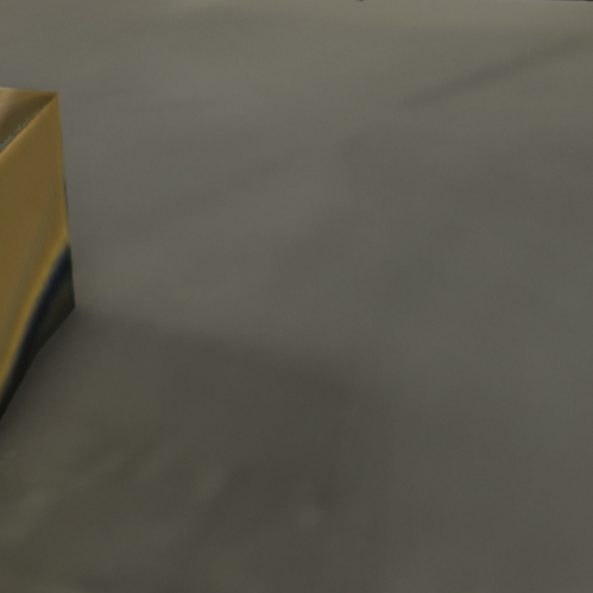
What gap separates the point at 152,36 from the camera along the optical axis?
22.7cm

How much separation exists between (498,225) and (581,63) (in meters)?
0.07

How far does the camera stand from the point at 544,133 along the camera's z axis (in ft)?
0.59

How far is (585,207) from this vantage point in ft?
0.52

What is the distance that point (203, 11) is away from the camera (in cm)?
24.5

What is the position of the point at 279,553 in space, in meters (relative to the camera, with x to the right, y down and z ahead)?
(-0.001, 0.020, 0.094)

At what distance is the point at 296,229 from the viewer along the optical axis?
0.15 metres

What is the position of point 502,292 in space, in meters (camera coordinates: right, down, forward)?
(0.023, 0.000, 0.135)

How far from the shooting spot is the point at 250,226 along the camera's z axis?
0.488 feet

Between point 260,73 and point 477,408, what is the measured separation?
10.7 centimetres

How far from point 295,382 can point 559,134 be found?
81mm

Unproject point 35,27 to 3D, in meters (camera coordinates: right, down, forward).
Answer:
(-0.050, -0.052, 0.231)

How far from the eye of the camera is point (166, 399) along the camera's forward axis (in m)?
0.11

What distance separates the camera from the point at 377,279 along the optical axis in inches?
5.37

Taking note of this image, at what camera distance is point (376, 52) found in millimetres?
214
